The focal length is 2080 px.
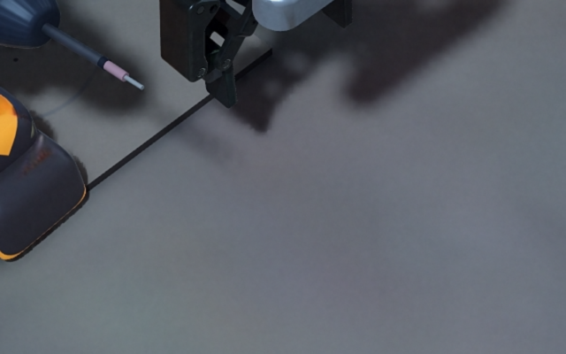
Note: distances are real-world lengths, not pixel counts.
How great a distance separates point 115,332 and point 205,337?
0.054 m

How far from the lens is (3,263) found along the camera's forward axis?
1.275 m

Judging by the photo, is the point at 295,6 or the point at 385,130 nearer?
the point at 295,6

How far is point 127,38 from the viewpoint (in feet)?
4.517

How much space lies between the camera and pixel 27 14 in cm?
108.9

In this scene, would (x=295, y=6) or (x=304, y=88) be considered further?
(x=304, y=88)

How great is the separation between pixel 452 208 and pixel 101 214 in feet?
0.714

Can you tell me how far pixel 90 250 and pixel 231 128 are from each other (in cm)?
12.7

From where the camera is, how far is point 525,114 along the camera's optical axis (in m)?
1.326

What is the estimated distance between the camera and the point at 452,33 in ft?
4.506

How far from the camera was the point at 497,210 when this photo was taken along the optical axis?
4.198 ft

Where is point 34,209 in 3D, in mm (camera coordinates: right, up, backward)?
(-150, -20, -1258)

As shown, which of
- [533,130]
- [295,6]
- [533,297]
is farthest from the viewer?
[533,130]

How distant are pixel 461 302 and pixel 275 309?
0.363 ft

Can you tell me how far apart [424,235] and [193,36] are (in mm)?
211

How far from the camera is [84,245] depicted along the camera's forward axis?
1.280m

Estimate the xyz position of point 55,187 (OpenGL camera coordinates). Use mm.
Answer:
(-138, -6, -1264)

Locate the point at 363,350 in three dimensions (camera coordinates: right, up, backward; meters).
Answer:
(0.047, -0.101, -1.221)

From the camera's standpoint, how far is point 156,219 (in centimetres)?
128.9

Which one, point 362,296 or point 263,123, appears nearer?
point 362,296

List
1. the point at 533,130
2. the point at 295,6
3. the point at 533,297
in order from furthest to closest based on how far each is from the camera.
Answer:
1. the point at 533,130
2. the point at 533,297
3. the point at 295,6

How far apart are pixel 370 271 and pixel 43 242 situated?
0.203 meters

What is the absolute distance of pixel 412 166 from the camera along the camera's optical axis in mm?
1305
